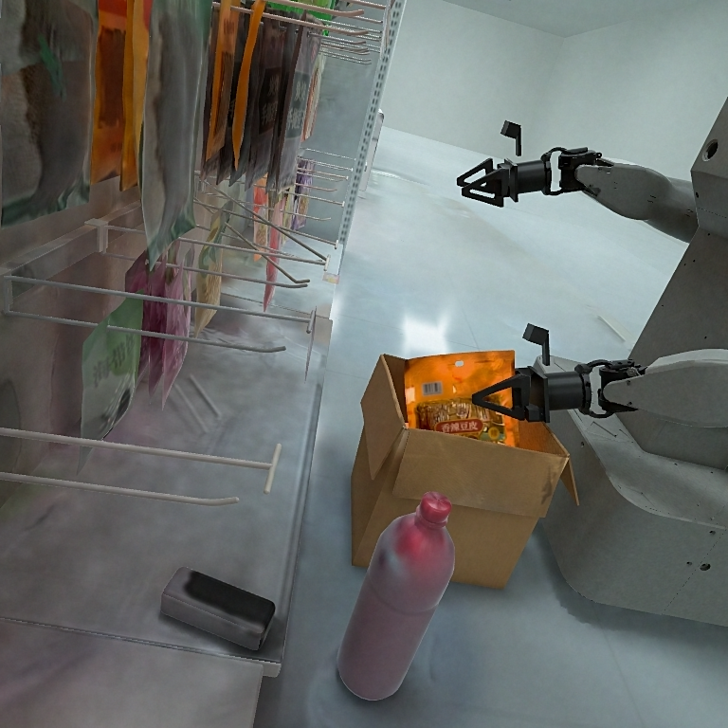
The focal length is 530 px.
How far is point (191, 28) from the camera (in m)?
0.387
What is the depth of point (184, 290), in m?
0.694
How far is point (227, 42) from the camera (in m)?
0.693
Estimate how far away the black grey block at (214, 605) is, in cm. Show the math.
True span ≈ 11.3 cm
Opposite edges: (165, 586), (270, 628)
Span in pixels = √((270 − 165)² + (628 − 586)²) = 113 px
Depth = focal length × true span ÷ span in pixels = 530 × 11.3 ÷ 113 = 53.0 cm
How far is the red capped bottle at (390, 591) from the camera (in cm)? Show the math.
True span ≈ 8.6 cm
Opposite edges: (363, 582), (436, 608)
Span in pixels = √((436 − 363)² + (608 − 582)²) = 77 px
Depth = focal length × true span ÷ span in pixels = 530 × 8.6 ÷ 77 = 59.2 cm
